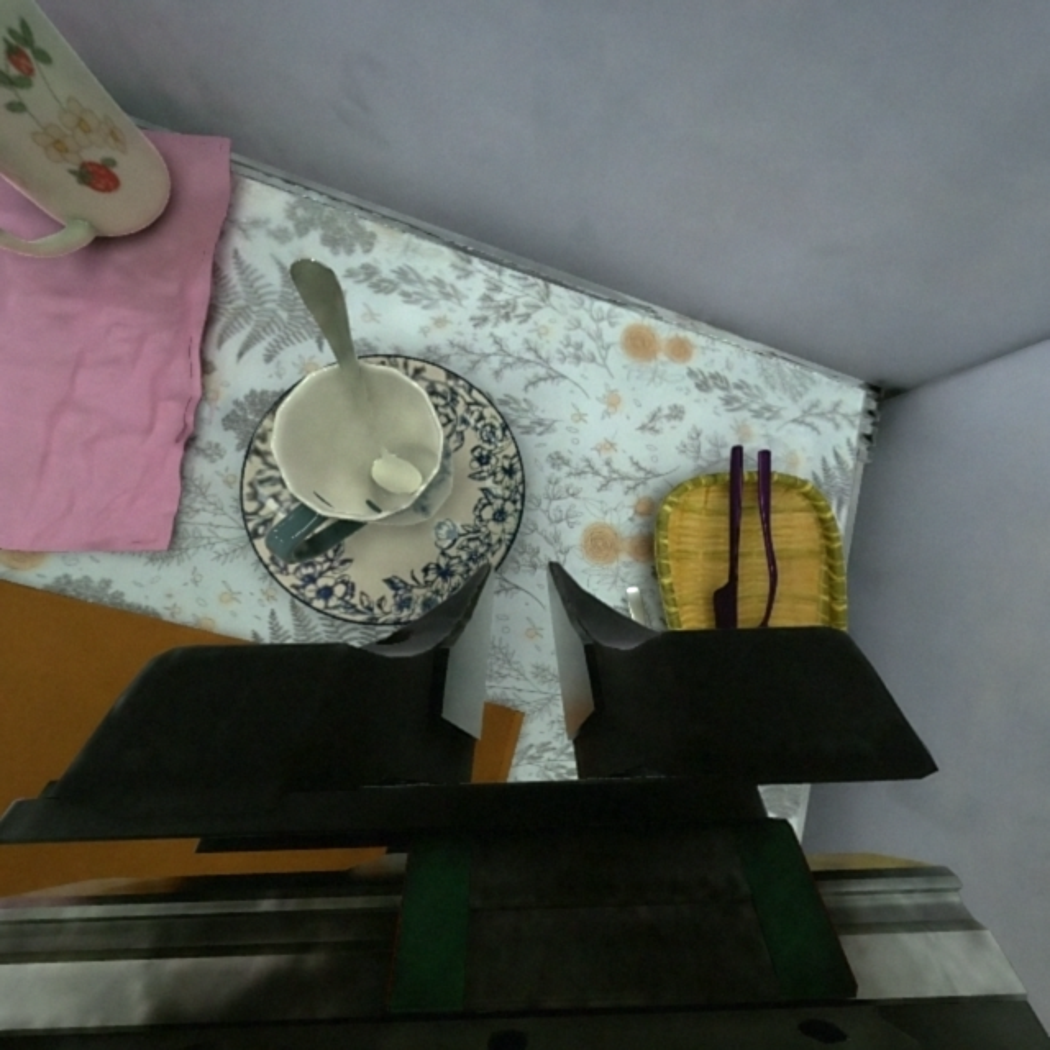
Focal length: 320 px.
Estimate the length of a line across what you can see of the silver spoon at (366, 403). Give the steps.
Real size ≈ 15.4 cm
Opposite edges: (304, 257), (404, 493)
Apparent size = √((404 - 304)² + (493 - 257)²) = 256 px
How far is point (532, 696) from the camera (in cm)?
27.9
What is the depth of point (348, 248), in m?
0.289
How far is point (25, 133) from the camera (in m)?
0.199
